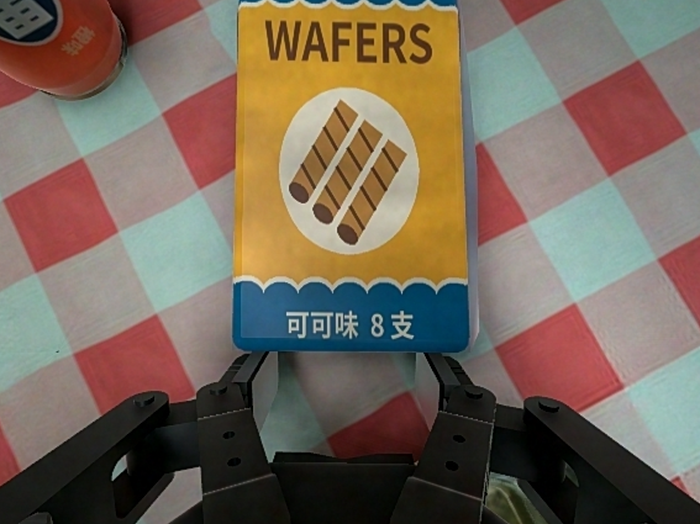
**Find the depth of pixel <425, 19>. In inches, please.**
Approx. 5.6 inches

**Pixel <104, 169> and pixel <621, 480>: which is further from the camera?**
Pixel <104, 169>

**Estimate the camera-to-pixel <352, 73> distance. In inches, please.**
Approx. 5.5 inches

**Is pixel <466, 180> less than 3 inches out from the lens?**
Nope

